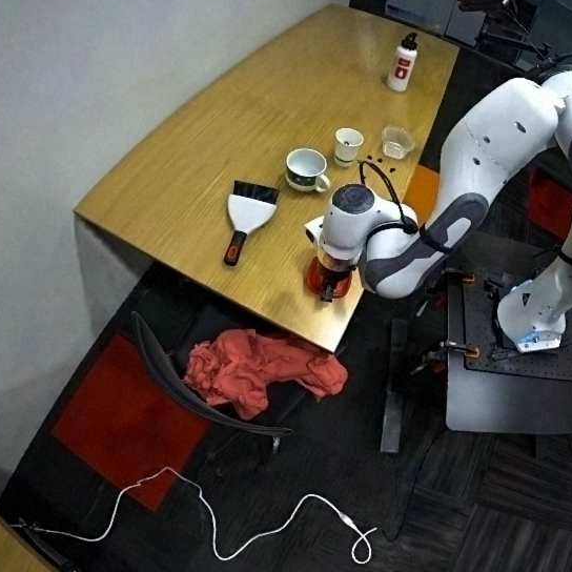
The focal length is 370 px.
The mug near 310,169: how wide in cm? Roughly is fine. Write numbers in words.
eleven centimetres
